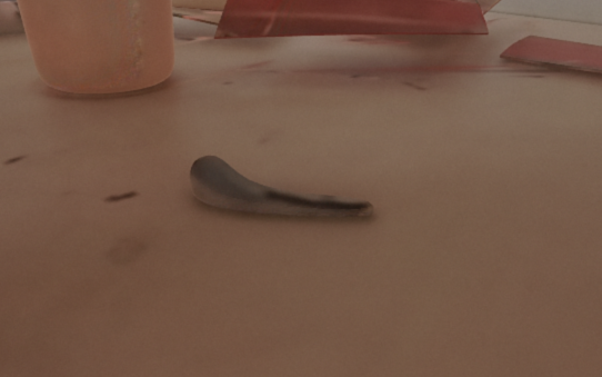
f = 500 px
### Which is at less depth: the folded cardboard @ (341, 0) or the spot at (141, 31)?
That's the spot at (141, 31).

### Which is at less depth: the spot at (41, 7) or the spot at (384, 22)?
That's the spot at (41, 7).

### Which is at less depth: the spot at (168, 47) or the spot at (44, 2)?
That's the spot at (44, 2).

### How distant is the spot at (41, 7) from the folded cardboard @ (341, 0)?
Straight line: 274 mm.

